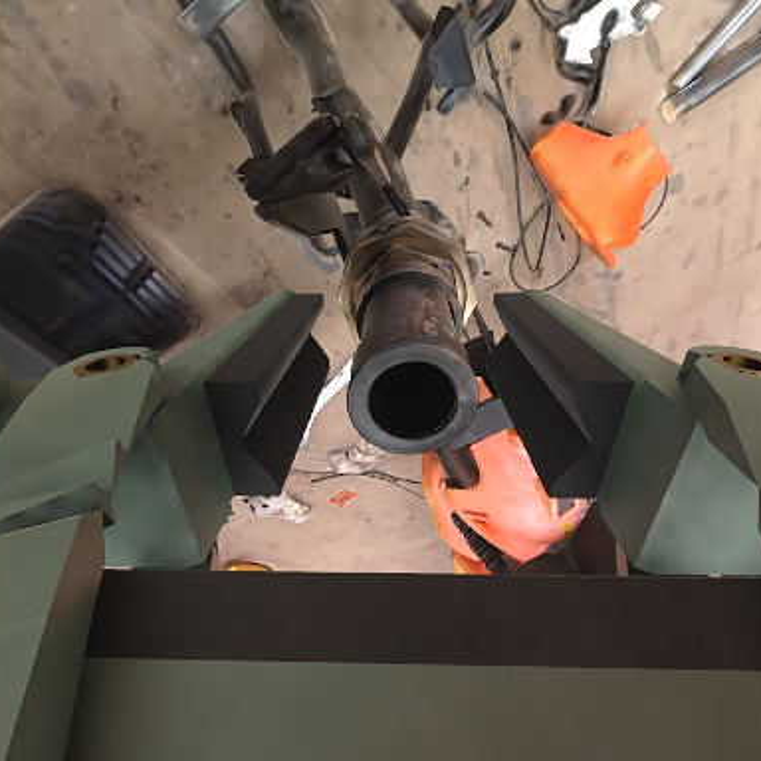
**Question:** How far vertically does the spot at (490, 413) sit from the gripper's forward line, in the gripper's own frame? (in mm) Answer in JSON. Positive means up.
**Answer:** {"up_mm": -61}

**Question:** What's the distance between the gripper's fingertips and the spot at (357, 248)? (in mm) Answer in JSON.
**Answer:** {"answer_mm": 36}

**Question:** Calculate the gripper-frame translation, excluding approach, that aligns the gripper with the spot at (438, 76). (in mm) Answer in JSON. Count right and up as positive.
**Answer:** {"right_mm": 30, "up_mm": 123}

**Question:** How deep is the spot at (490, 413) relative to the fingertips, in the gripper's pointing direction? (in mm) Answer in JSON.
**Answer:** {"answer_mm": 55}

